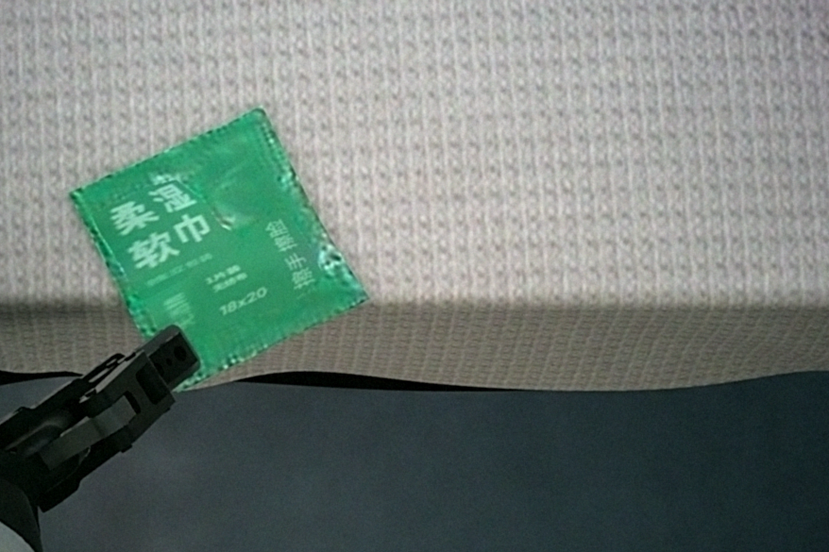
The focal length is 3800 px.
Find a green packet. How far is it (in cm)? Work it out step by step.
Pixel: (211, 254)
Edge pixels: (169, 149), (270, 346)
Apparent span = sqrt((270 - 169)^2 + (346 - 149)^2) = 221 px
True span: about 9.6 cm
Distance from the camera = focal length * true span / apparent span = 3800 * 9.6 / 221 = 165.1 cm
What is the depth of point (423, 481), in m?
2.354
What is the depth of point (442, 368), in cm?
174.9
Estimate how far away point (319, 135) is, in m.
1.645
